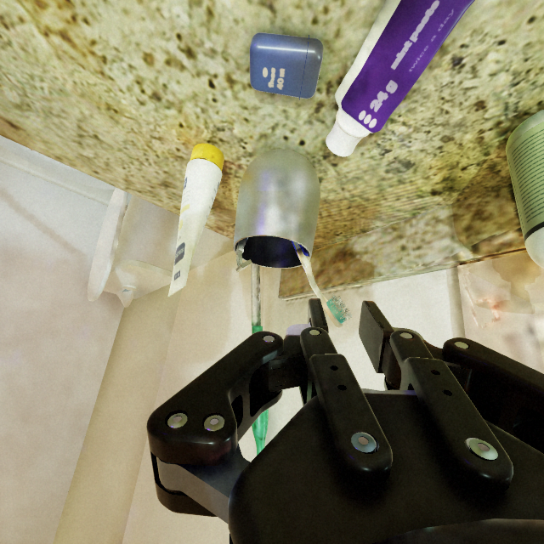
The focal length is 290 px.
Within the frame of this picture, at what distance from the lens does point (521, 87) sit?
0.22m

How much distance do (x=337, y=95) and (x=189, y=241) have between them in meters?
0.18

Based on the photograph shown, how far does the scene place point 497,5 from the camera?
0.18 meters

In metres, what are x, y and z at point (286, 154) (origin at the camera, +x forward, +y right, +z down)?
(0.288, 0.014, -0.116)

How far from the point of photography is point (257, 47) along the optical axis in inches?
7.98

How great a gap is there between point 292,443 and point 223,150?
0.31m

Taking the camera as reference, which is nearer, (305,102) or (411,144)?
(305,102)

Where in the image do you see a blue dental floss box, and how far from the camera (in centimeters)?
(289,73), 21.6 centimeters

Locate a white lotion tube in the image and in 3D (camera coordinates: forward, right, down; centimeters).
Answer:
(205,173), at (29.9, -6.8, -10.0)

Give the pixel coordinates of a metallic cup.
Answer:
(295, 195)

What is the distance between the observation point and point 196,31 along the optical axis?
214 mm

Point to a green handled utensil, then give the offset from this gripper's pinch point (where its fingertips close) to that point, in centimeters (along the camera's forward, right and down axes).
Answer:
(256, 296), offset (37.6, -6.7, 2.0)

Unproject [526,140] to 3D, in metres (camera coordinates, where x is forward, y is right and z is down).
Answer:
(0.237, 0.206, -0.106)

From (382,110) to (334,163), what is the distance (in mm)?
95

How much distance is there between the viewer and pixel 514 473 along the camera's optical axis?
66 mm

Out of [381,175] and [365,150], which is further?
[381,175]

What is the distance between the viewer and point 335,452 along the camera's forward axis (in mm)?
67

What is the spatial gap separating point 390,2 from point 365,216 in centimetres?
25.0

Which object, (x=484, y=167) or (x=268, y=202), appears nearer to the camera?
(x=268, y=202)

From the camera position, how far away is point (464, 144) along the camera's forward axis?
0.28m

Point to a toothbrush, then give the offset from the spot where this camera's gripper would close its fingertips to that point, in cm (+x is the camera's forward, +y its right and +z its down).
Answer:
(330, 308), offset (9.7, 1.4, 0.9)

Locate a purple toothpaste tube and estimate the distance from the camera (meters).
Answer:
[376,62], 0.208 meters

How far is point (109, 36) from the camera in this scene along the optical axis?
0.22 meters
